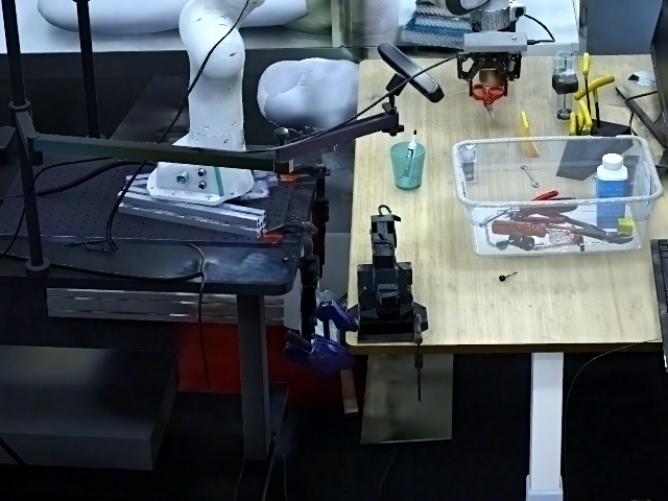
<question>From where this photo was taken, how far away is the teal cup located at (408, 168)? Round it. Answer in a sentence.</question>
<answer>I'd estimate 4.2 m.</answer>
<question>Estimate how far from the lens the red scissors located at (491, 99) is. Round it. Answer in a sentence.</question>
<answer>I'd estimate 4.4 m.</answer>
<question>For this image, is the camera closer to the surface at (79, 472) or not, when compared with the surface at (336, 128)? Yes or no?</question>
<answer>No.</answer>
<question>What's the range from the camera to the surface at (152, 25)? Round it. Tell me briefly.</question>
<answer>About 4.9 m.</answer>
<question>For this image, determine the depth of the surface at (109, 278). Round it. Tell me briefly.</question>
<answer>4.0 m or so.</answer>
<question>Give me the range from the camera to the surface at (562, 493). Round it. Tell me briefly.</question>
<answer>4.0 m, roughly.</answer>
